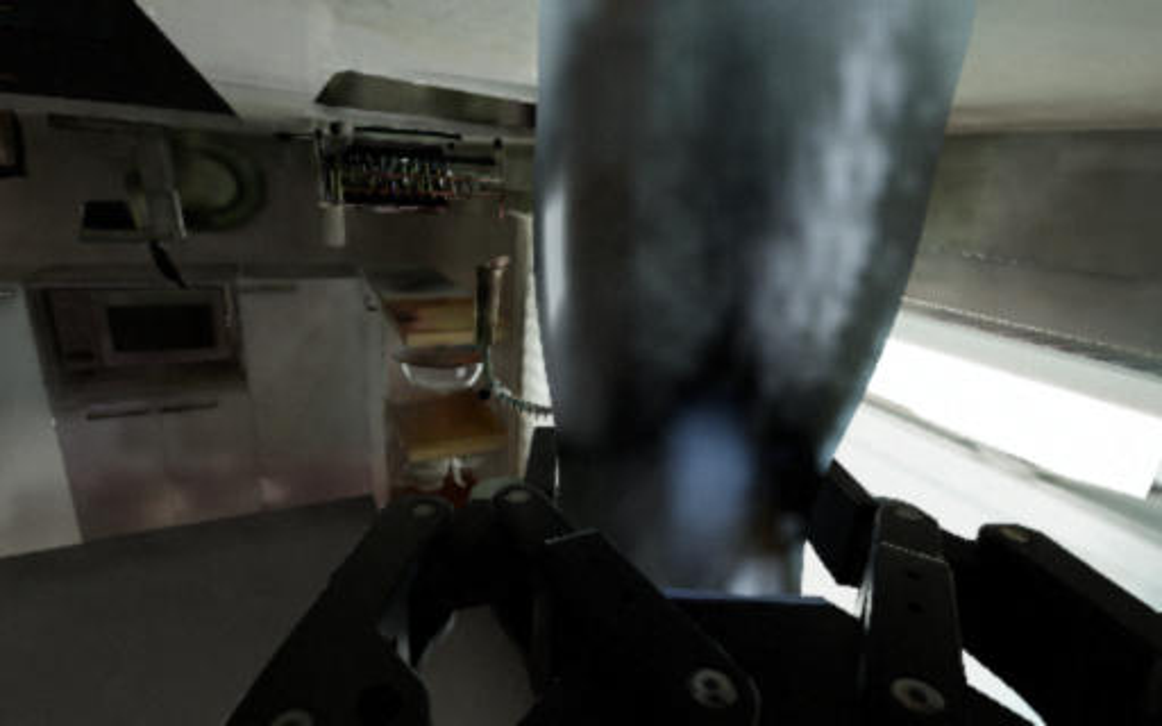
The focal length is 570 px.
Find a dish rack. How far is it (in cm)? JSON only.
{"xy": [352, 162], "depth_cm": 136.8}
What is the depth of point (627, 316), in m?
0.103
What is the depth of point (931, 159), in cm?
9.9
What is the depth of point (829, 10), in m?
0.080
